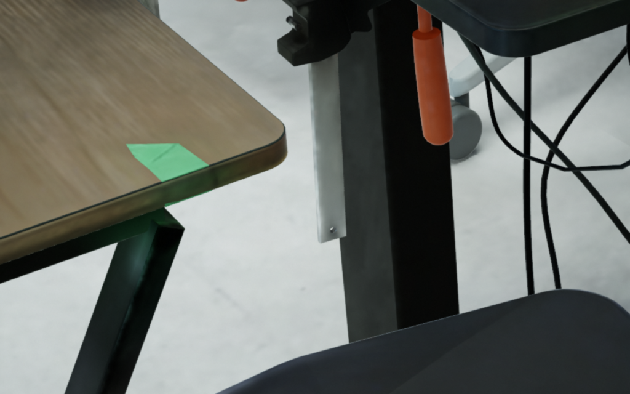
farther from viewpoint the spot at pixel (63, 265) vs the clamp located at (317, 33): The spot at pixel (63, 265)
the clamp located at (317, 33) → the spot at pixel (465, 266) length: 1.0 meters
the spot at pixel (183, 229) depth estimate: 1.1 meters
farther from lens, the spot at pixel (178, 13) or the spot at pixel (533, 233): The spot at pixel (178, 13)
closer: the spot at pixel (538, 174) or the spot at pixel (44, 93): The spot at pixel (44, 93)
measured depth of the spot at pixel (465, 266): 2.2 meters
Euclidean the spot at pixel (63, 265)–the spot at pixel (538, 174): 0.5 meters
the spot at pixel (183, 229) → the spot at pixel (178, 13) length: 1.7 meters
